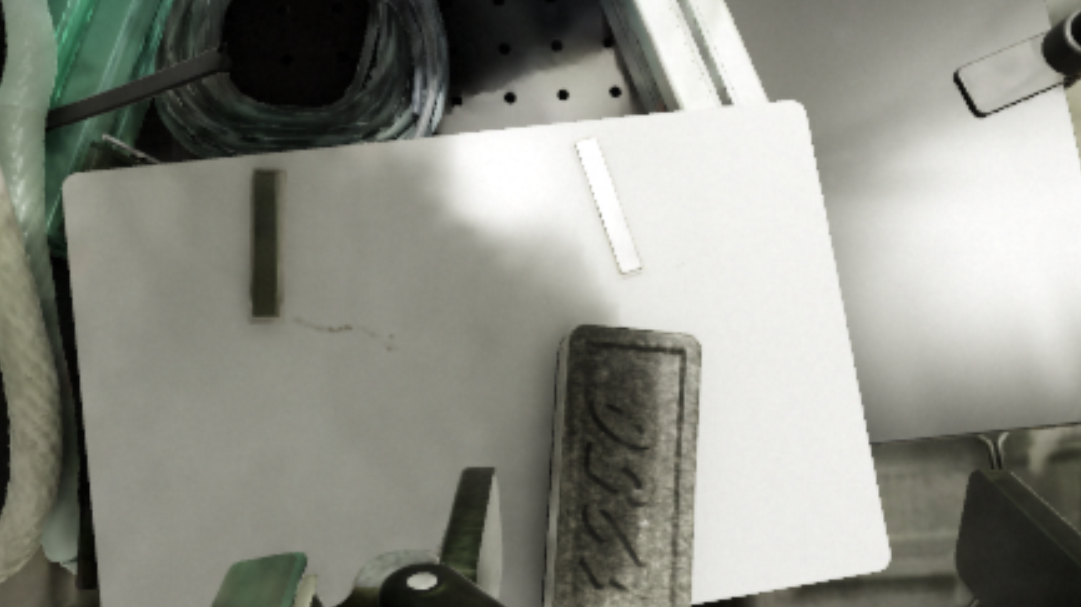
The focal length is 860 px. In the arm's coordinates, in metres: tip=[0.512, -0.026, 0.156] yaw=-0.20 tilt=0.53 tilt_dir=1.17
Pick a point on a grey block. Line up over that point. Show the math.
Grey block: at (607, 468)
Where the gripper would land: (608, 504)
Error right in the picture ≈ 0.000 m
Error up in the picture ≈ 0.012 m
Picture right, in the arm's axes = (cos(yaw), sin(yaw)) = (cos(-0.20), sin(-0.20)) = (0.980, -0.199)
Picture up, in the arm's axes = (-sin(yaw), cos(yaw)) = (0.199, 0.980)
Move = error right · picture right + error up · picture up = 0.000 · (0.980, -0.199) + 0.012 · (0.199, 0.980) = (0.002, 0.012) m
New position = tip + move = (0.512, -0.026) + (0.002, 0.012) = (0.514, -0.014) m
Length of the move = √(0.002² + 0.012²) = 0.012 m
Lined up before the move (within 0.02 m)? 0.012 < 0.02, so yes
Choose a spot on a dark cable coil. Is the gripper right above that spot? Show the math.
Dark cable coil: at (403, 8)
Where the gripper would land: (608, 504)
Error right in the picture ≈ -0.084 m
Error up in the picture ≈ 0.216 m
Picture right, in the arm's axes = (cos(yaw), sin(yaw)) = (cos(-0.20), sin(-0.20)) = (0.980, -0.199)
Picture up, in the arm's axes = (-sin(yaw), cos(yaw)) = (0.199, 0.980)
Move = error right · picture right + error up · picture up = -0.084 · (0.980, -0.199) + 0.216 · (0.199, 0.980) = (-0.039, 0.228) m
New position = tip + move = (0.512, -0.026) + (-0.039, 0.228) = (0.473, 0.202) m
Length of the move = √((-0.039)² + 0.228²) = 0.231 m
Lined up (within 0.02 m)? 0.231 ≥ 0.02, so no
